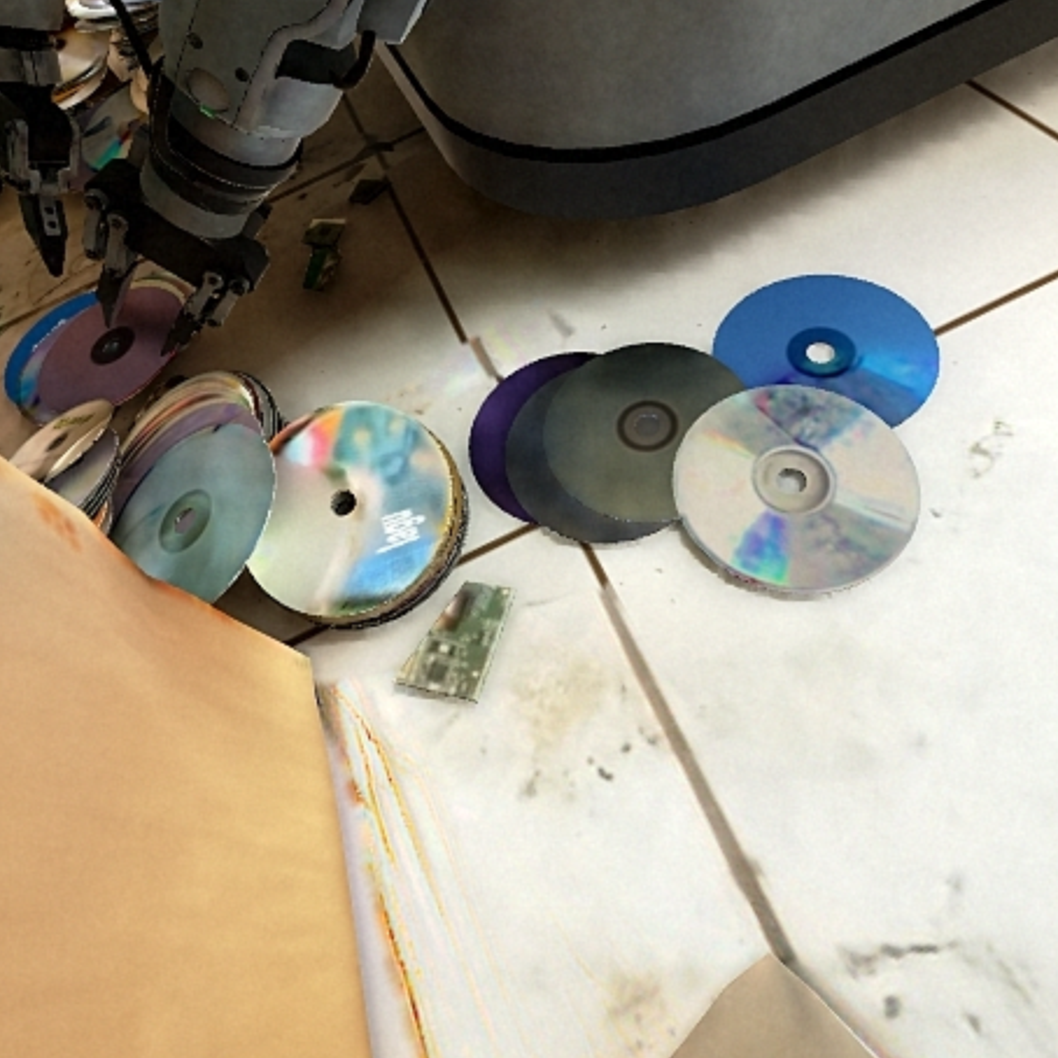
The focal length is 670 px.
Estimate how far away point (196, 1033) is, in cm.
16.6
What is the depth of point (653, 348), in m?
0.405
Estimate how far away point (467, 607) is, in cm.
34.9
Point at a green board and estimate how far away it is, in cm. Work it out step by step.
Location: (441, 667)
Edges: (435, 692), (472, 583)
Size in the image = √((472 − 435)² + (692 − 583)²) = 115 px
Real size ≈ 5.8 cm
Distance = focal length × real size / size in the image = 670 × 5.8 / 115 = 33.8 cm
